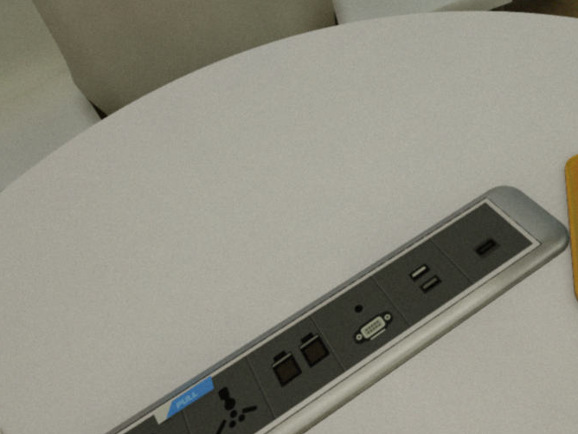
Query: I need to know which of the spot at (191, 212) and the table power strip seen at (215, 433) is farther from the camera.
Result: the spot at (191, 212)
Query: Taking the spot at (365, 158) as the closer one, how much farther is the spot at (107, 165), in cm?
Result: about 12.5 centimetres
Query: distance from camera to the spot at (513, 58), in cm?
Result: about 46.8 centimetres
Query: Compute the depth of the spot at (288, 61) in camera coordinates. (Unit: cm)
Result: about 59.9 centimetres
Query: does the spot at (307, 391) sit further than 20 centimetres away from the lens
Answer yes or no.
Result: yes
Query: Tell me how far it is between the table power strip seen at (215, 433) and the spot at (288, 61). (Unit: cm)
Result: about 43.8 centimetres
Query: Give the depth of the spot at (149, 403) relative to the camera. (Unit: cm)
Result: about 35.3 centimetres
